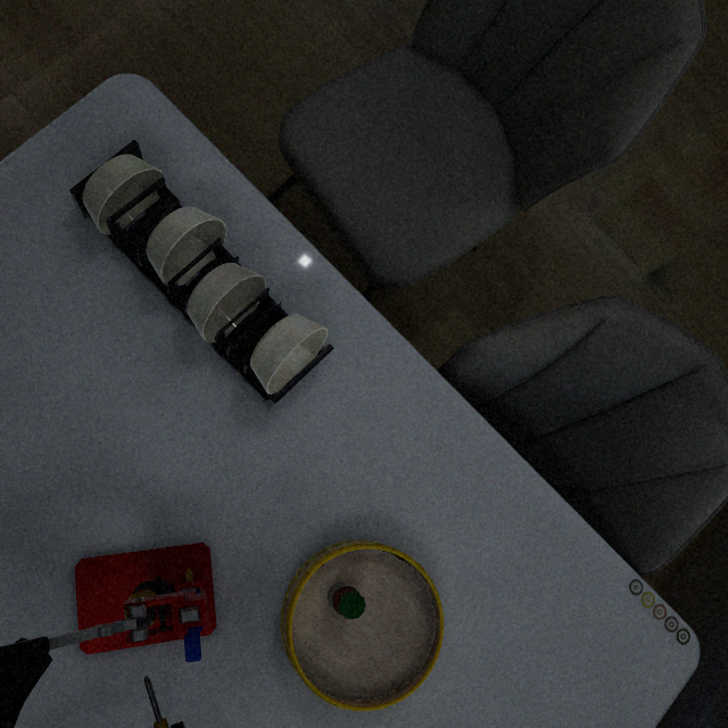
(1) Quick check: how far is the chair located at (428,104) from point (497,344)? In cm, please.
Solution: 61.4 cm
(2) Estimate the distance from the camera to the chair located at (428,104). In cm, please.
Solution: 148.9 cm
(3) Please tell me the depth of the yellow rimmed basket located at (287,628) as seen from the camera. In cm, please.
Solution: 95.8 cm
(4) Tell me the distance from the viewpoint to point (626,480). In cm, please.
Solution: 120.2 cm
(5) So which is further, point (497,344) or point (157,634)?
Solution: point (497,344)
